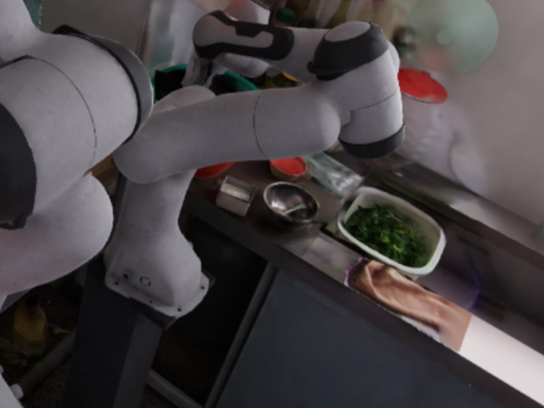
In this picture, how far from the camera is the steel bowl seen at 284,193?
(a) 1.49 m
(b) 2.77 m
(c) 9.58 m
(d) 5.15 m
a
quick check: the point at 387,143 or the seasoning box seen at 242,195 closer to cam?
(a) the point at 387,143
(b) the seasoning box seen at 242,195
a
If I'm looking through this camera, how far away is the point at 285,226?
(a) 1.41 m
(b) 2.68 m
a
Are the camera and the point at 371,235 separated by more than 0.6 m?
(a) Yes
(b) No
a
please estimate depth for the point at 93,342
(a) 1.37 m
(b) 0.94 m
a
